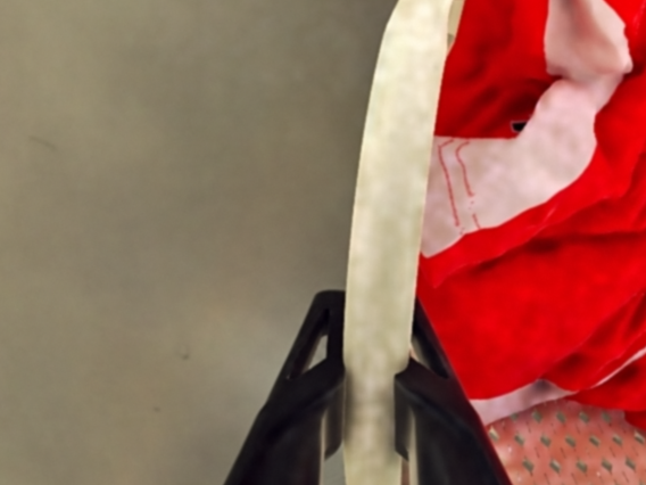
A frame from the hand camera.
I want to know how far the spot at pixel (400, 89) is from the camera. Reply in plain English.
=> 0.072 m or so.
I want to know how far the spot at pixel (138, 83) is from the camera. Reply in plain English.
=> 0.255 m or so.
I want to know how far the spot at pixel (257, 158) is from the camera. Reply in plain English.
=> 0.262 m or so.
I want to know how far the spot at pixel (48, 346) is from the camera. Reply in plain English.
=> 0.299 m or so.
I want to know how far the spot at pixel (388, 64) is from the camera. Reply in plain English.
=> 0.073 m or so.
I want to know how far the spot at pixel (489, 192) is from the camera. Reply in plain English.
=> 0.130 m or so.
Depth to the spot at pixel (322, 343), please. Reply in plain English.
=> That's 0.287 m.
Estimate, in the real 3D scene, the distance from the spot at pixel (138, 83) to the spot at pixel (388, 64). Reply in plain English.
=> approx 0.215 m
